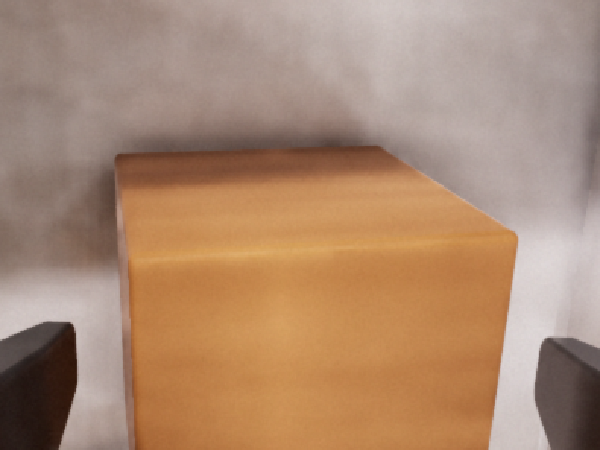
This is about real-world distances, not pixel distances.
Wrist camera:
### Please compute the straight-line distance between point (84,339) and point (0,23).
Around 0.059 meters.

### Need depth of point (337,239) from the camera.
Around 0.090 meters.

### If I drew a straight line from point (176,245) to point (0,20), how long would it be?
Around 0.057 meters.

